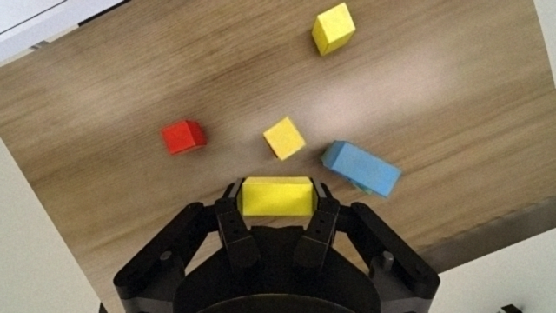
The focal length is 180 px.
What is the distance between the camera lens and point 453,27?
0.664 feet

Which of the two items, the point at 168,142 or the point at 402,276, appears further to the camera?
the point at 168,142

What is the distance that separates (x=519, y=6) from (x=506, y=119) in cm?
12.5

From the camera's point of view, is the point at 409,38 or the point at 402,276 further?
the point at 409,38

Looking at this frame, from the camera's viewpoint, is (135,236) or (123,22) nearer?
(123,22)

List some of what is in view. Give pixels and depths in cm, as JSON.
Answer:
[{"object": "yellow cube", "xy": [286, 137], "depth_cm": 15.9}, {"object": "yellow bar", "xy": [271, 196], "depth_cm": 15.4}, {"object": "red cube", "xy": [185, 143], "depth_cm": 18.7}, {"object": "blue bar", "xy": [356, 159], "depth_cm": 16.0}]

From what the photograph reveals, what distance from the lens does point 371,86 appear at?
210 mm

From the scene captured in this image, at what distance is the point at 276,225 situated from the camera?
0.229 metres

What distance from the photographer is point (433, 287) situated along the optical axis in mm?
71

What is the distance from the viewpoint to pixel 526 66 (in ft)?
0.680

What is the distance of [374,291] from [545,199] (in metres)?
0.338

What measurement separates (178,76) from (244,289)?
0.741 ft

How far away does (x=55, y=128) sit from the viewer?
21.5 centimetres

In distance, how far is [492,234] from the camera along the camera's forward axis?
0.230m

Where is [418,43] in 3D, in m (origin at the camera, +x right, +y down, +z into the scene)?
(0.161, -0.130, 0.204)

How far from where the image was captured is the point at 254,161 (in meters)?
0.220

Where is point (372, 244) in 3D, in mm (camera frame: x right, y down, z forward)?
(53, 49, 100)

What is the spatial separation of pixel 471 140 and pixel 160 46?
1.270 feet
